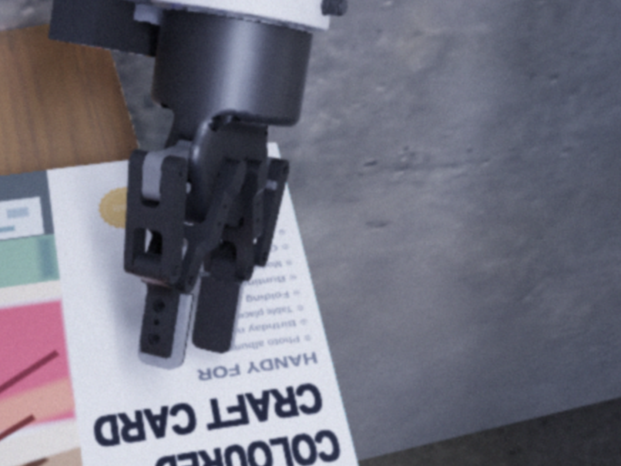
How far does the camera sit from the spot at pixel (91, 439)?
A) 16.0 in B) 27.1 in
B
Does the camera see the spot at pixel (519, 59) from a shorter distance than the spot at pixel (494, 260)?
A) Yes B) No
A
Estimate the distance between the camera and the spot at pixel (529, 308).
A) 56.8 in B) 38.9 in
A
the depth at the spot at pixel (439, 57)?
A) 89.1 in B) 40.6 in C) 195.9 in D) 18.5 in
B
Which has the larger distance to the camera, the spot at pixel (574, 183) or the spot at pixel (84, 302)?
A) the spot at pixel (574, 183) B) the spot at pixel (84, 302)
A
